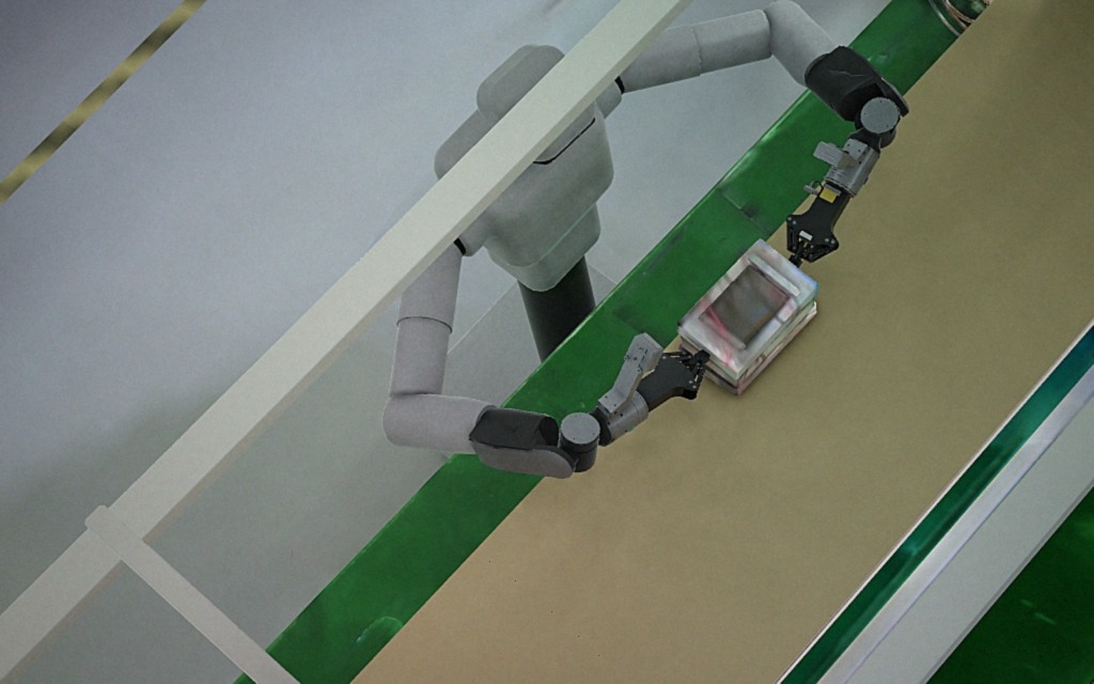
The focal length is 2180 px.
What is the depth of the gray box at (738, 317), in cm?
354.5
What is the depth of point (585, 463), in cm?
324.0
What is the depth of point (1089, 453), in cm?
278.7
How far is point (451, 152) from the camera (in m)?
3.54
